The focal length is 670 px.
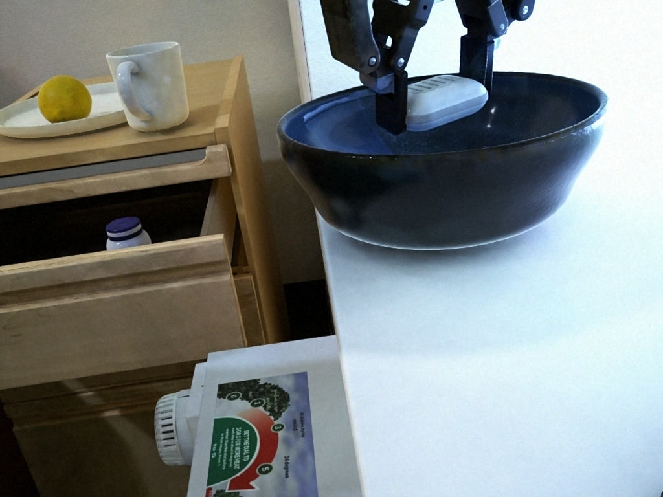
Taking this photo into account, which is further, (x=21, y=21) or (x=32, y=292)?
(x=21, y=21)

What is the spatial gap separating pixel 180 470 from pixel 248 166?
1.579ft

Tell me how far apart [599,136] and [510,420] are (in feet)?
0.530

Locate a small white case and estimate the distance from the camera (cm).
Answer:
(436, 99), 37.5 cm

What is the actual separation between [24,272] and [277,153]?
0.987m

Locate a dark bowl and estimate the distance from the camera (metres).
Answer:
[550,118], 0.411 metres

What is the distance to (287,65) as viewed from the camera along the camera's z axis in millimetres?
1524

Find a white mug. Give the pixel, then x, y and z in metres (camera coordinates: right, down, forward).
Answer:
(157, 76), at (-0.214, -0.211, 0.821)

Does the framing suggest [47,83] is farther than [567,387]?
Yes

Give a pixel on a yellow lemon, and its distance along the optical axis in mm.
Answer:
(61,98), 874 mm

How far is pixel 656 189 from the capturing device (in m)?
0.410

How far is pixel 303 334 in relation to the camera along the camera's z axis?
1.775 meters

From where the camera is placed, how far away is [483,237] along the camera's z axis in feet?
1.085

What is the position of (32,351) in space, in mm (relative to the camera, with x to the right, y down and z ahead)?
(-318, 110, 710)

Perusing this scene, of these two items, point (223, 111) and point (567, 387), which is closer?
point (567, 387)

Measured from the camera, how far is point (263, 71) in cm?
152.5

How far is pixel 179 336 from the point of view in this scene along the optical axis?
717mm

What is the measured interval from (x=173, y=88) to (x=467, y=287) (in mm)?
618

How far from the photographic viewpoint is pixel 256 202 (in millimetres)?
1100

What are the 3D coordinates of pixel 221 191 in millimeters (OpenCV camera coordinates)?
(-152, -78, 918)

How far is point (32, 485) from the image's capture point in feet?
3.815
